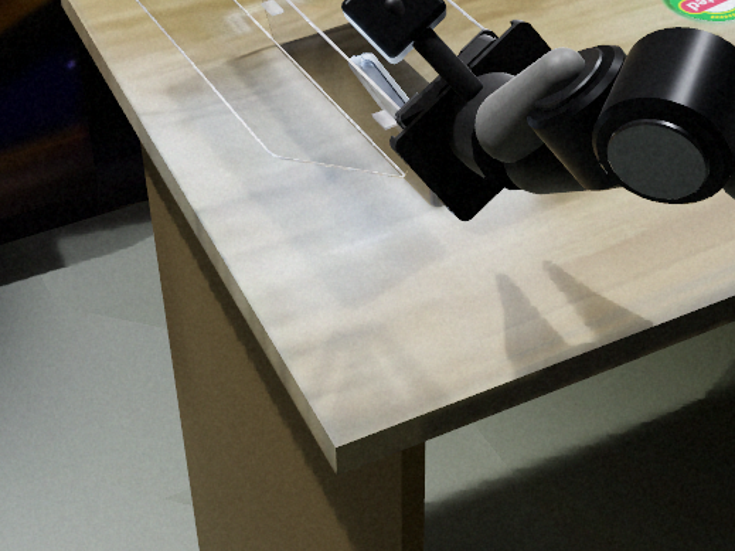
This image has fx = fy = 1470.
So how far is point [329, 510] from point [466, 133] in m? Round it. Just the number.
0.5
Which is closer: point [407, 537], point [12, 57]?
point [407, 537]
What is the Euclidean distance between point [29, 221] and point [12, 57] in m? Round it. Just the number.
0.4
